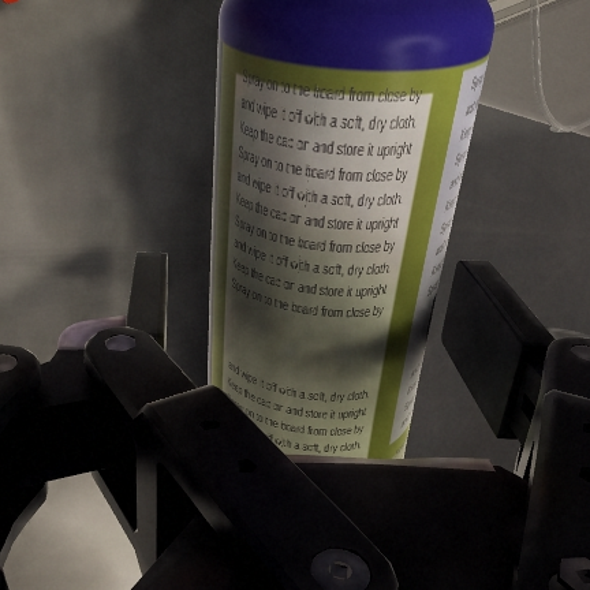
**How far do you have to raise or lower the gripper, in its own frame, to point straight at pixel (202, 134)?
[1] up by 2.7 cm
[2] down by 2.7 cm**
[1] up by 2.7 cm

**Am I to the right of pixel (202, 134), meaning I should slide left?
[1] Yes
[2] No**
[1] Yes

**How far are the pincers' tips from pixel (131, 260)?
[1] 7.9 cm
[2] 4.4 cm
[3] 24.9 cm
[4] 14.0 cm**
[2] 4.4 cm

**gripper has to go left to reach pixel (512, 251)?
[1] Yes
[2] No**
[2] No

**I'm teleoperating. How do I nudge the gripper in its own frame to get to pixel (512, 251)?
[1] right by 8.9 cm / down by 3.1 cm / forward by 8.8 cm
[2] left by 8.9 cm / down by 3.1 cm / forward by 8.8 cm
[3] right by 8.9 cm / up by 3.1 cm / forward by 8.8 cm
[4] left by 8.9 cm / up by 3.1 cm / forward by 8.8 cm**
[1] right by 8.9 cm / down by 3.1 cm / forward by 8.8 cm

